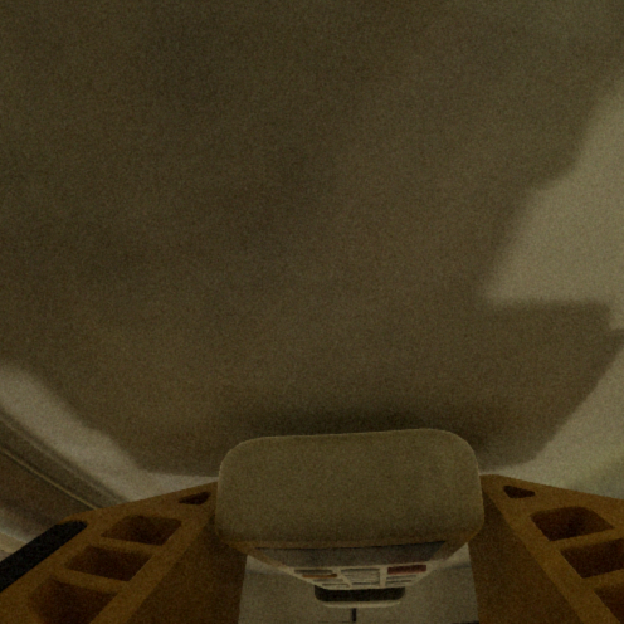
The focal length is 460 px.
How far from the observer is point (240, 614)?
0.973 ft

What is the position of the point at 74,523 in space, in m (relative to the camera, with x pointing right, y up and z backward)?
(-0.040, -0.036, -0.065)

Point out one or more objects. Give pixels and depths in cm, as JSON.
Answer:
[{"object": "white air conditioner remote", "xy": [315, 496], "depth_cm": 6.6}]

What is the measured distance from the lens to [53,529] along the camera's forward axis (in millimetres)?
63

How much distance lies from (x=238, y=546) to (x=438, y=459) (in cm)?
3.7

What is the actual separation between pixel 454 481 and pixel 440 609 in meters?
0.296

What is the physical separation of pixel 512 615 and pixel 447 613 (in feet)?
0.943

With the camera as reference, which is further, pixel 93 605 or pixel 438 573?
pixel 438 573

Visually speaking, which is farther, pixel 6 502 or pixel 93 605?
pixel 6 502

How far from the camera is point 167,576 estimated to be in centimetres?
5.4

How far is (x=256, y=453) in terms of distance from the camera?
0.072 m

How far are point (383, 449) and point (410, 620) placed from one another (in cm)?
29.6

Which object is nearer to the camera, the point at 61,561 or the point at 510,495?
the point at 61,561

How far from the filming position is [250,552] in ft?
0.257

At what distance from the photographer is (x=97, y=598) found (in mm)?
49

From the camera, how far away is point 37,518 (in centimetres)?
10.8

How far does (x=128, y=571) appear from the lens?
0.061m

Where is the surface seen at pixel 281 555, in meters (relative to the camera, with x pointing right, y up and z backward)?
(-0.006, -0.046, -0.079)
